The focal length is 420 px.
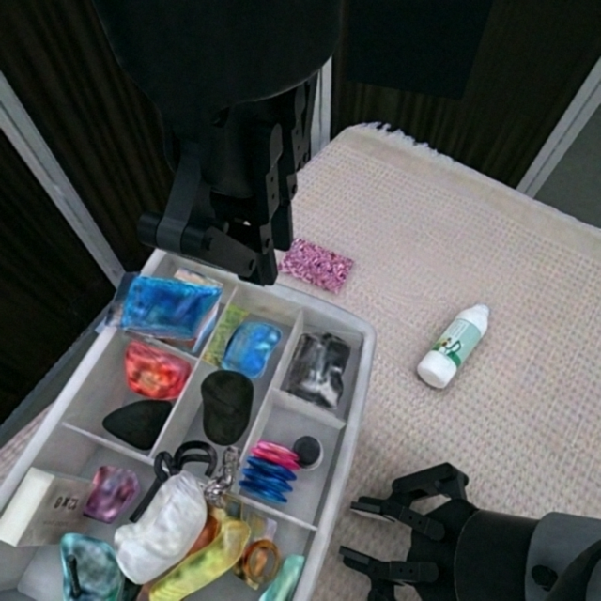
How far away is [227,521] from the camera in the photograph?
21.0cm

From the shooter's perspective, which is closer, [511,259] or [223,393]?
[223,393]

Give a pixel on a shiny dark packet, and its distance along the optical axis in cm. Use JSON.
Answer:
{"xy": [315, 378], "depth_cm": 27.0}

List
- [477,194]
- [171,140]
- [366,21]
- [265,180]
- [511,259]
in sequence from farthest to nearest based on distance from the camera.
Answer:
[477,194] → [511,259] → [265,180] → [171,140] → [366,21]

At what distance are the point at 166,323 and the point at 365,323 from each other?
124 millimetres

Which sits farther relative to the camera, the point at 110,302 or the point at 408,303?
the point at 110,302

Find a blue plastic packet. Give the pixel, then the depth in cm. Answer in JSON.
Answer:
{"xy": [188, 324], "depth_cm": 25.2}

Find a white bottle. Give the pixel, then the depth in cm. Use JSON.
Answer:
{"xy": [456, 349], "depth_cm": 46.3}

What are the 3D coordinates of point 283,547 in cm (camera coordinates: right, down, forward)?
(-1.0, 13.7, 23.5)

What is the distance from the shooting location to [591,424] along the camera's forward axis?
0.46 metres

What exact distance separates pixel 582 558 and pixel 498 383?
0.37 meters

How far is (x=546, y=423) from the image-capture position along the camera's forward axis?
462mm

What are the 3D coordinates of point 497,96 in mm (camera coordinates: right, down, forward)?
(389, -404, 836)

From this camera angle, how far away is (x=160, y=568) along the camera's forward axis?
188mm

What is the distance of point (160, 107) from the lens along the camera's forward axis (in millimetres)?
129

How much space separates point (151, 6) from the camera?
10.2cm

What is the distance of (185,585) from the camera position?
0.20 metres

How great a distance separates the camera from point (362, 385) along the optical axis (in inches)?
10.22

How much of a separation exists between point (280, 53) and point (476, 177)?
609 mm

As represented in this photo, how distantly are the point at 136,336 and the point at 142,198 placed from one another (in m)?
0.71
